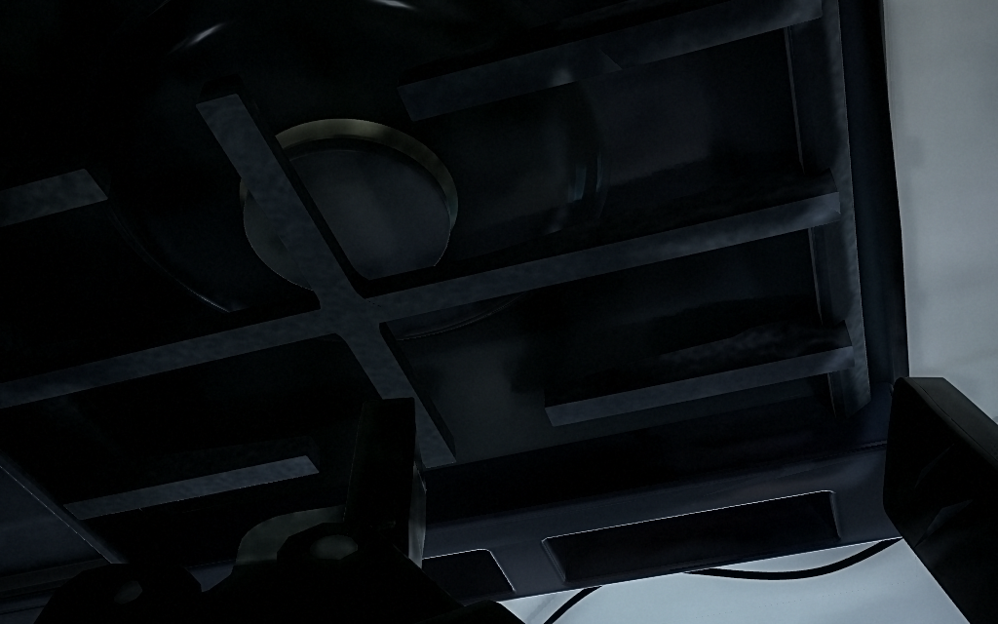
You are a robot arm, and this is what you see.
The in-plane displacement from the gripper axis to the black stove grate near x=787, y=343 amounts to 71 mm right and 43 mm down.
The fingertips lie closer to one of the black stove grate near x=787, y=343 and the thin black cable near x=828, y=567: the black stove grate.
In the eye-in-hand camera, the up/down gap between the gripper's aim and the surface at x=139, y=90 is 30 mm up.
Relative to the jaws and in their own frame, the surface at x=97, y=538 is 146 mm left, 128 mm down and 198 mm forward.
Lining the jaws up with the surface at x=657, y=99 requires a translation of 33 mm right and 24 mm up.
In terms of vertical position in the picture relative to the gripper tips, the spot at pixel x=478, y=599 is further down.
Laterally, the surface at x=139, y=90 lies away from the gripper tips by 106 mm left.
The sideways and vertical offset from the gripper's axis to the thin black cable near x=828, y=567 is 111 mm right and 151 mm down.
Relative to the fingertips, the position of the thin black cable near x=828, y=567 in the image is lower.
